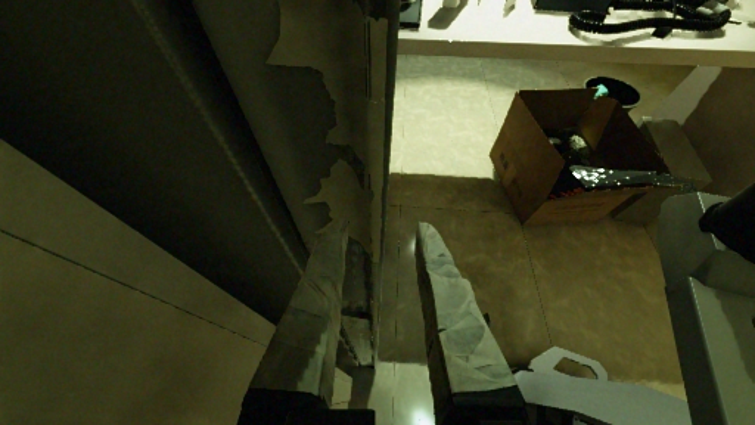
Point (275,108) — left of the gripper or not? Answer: Yes.
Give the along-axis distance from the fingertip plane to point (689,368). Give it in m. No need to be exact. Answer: 0.03 m.
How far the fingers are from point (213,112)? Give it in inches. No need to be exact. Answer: 3 in.
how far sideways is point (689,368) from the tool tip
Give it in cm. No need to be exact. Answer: Right: 36 cm.
